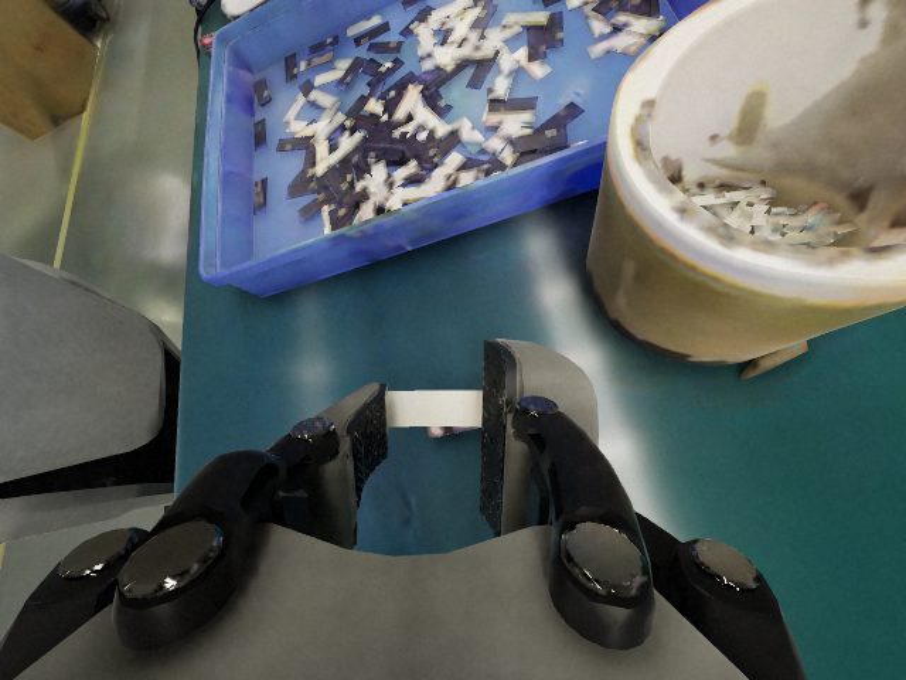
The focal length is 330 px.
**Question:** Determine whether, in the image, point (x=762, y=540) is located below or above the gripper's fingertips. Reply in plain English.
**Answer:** Point (x=762, y=540) appears below the gripper's fingertips in the image.

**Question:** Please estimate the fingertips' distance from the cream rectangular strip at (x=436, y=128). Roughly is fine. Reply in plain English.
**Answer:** Estimated at 21 centimetres.

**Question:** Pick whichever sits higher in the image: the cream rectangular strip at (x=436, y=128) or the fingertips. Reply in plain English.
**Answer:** In the image, the cream rectangular strip at (x=436, y=128) appears higher than the fingertips.

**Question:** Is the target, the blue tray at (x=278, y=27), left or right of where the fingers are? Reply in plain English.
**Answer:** Left!

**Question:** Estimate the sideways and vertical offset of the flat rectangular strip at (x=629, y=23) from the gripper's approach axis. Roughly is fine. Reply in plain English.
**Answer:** Move the gripper 12 centimetres to the right and 19 centimetres up.

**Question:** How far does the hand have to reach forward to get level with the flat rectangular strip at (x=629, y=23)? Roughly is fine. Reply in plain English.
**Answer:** Around 15 centimetres forward.

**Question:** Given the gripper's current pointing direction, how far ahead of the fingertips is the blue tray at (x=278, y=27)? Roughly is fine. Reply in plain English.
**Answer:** Looks like 24 centimetres.

